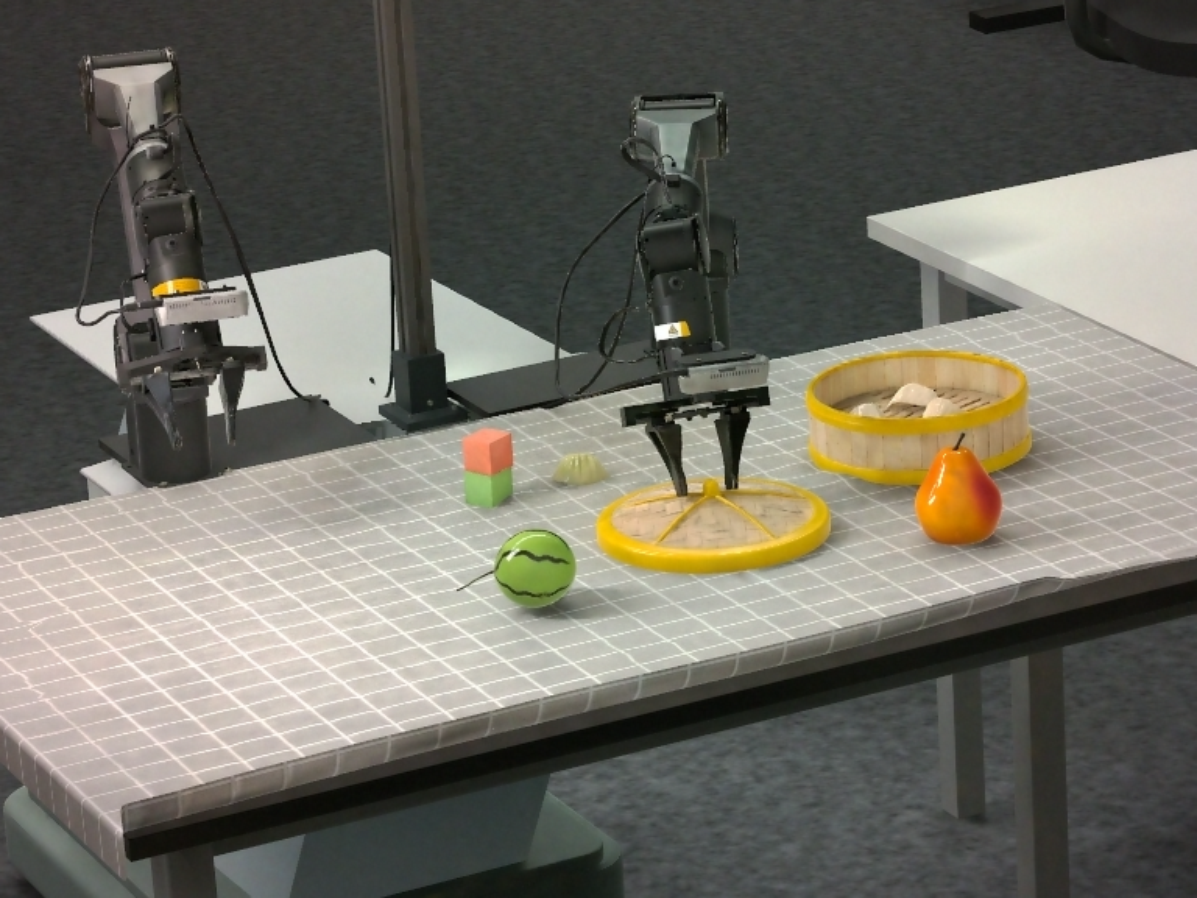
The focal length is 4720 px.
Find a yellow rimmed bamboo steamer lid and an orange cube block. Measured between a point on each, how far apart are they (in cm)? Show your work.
Yellow rimmed bamboo steamer lid: pixel (677, 544), depth ≈ 442.6 cm
Orange cube block: pixel (494, 456), depth ≈ 459.8 cm
Offset across the image ≈ 19.4 cm
Depth offset = 459.8 − 442.6 = 17.2 cm
Distance = √(offset across the image² + depth offset²) = √(19.4² + 17.2²) = 25.9 cm
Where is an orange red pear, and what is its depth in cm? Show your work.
Pixel: (965, 502)
Opposite edges: (932, 464), (980, 540)
Apparent size = √((980 − 932)² + (540 − 464)²) = 90 px
Actual size ≈ 8.4 cm
Depth = focal length × actual size / apparent size = 4720 × 8.4 / 90 = 440.5 cm
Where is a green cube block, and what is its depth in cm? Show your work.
Pixel: (476, 490)
Opposite edges: (464, 491), (512, 486)
Apparent size = √((512 − 464)² + (491 − 486)²) = 48 px
Actual size ≈ 4.7 cm
Depth = focal length × actual size / apparent size = 4720 × 4.7 / 48 = 462.2 cm
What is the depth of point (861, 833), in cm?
566.7
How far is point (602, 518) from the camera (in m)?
4.515
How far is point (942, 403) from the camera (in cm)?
465.6
